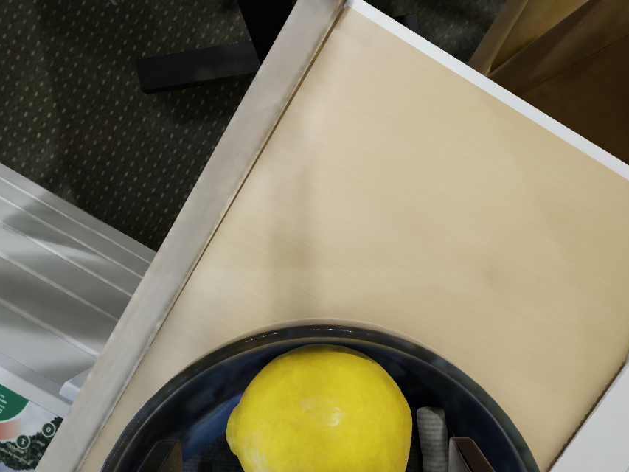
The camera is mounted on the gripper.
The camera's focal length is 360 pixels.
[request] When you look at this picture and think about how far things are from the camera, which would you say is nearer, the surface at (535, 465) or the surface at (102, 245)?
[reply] the surface at (535, 465)
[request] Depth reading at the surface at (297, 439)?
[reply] about 121 millimeters
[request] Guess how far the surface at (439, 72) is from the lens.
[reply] about 187 millimeters
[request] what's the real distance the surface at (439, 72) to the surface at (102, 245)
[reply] about 613 millimeters
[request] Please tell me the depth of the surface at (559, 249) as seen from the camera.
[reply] about 193 millimeters
